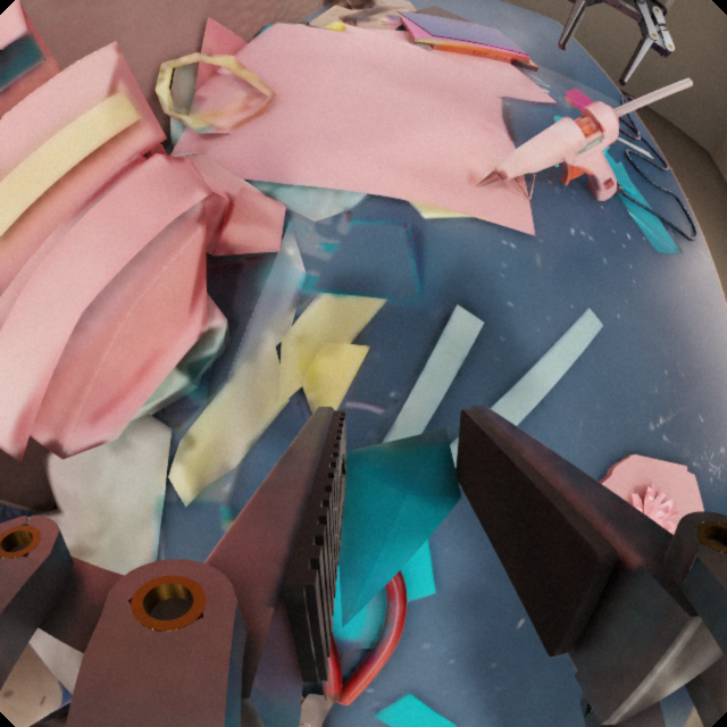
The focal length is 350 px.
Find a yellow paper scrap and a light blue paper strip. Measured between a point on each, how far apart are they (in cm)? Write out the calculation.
Yellow paper scrap: at (320, 382), depth ≈ 17.5 cm
Light blue paper strip: at (436, 370), depth ≈ 18.1 cm
Offset across the image ≈ 6.1 cm
Depth offset = 18.1 - 17.5 = 0.6 cm
Distance = sqrt(offset across the image^2 + depth offset^2) = sqrt(6.1^2 + 0.6^2) = 6.1 cm
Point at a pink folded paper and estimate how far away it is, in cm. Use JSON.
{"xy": [69, 386], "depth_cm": 9.1}
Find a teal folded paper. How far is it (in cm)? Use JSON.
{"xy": [415, 482], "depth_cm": 8.9}
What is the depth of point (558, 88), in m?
0.331
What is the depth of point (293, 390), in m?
0.174
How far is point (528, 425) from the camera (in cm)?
17.6
